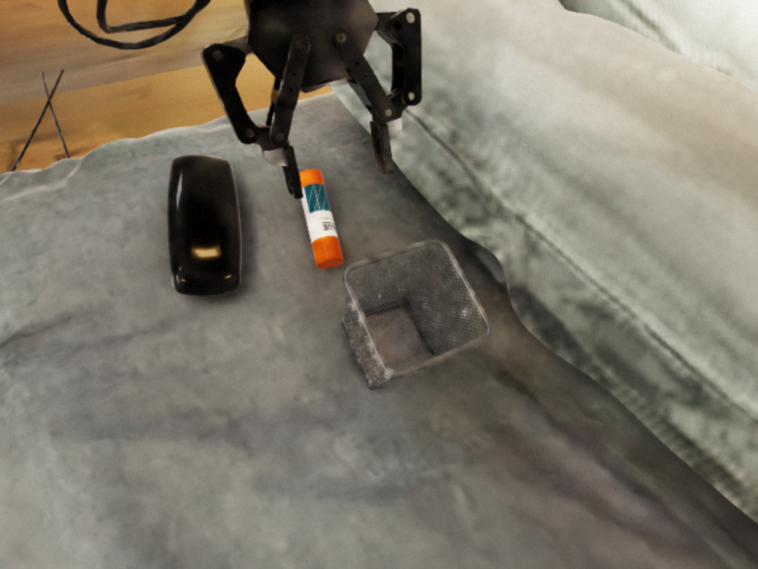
The estimated width of the black case seen at (198,194) is 6.5 centimeters.
